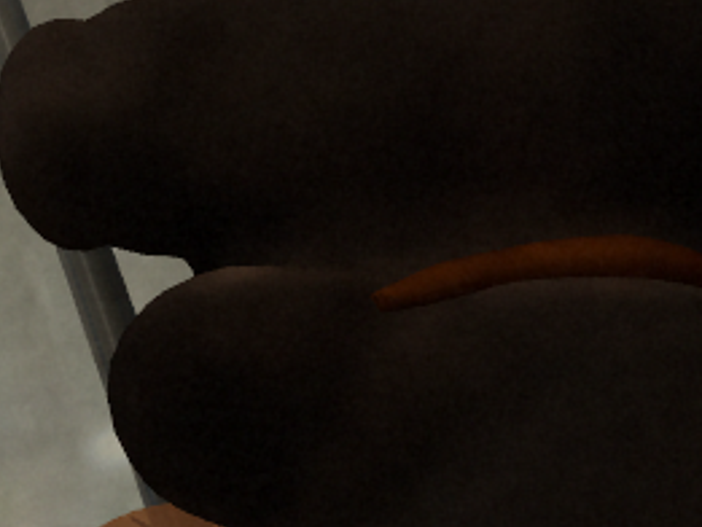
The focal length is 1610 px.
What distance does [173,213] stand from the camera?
88 mm

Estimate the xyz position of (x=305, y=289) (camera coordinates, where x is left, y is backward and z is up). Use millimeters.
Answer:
(2, -81, -1)

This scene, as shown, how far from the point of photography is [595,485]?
7.2 cm

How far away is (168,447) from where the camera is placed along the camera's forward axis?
0.261ft

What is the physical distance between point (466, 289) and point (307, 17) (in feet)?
0.057

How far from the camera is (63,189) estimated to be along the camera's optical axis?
88 mm

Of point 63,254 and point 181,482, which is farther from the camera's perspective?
point 63,254

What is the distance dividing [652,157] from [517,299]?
1.2 cm

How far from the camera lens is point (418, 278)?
0.081 meters

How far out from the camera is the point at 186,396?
7.8 centimetres

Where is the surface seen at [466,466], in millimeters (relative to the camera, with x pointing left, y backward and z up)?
(-6, -78, -10)

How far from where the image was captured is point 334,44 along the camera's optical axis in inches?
3.36

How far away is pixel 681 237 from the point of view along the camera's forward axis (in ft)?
0.287

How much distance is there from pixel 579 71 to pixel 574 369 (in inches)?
0.64

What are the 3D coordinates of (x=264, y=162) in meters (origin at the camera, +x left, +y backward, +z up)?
(0.005, -0.086, 0.005)

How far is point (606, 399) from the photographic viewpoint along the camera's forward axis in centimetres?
7.5

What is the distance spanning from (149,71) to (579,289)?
2.6 cm

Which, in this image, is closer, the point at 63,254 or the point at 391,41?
the point at 391,41
